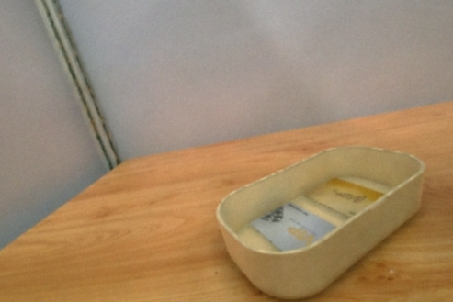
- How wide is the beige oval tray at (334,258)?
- 16.4cm
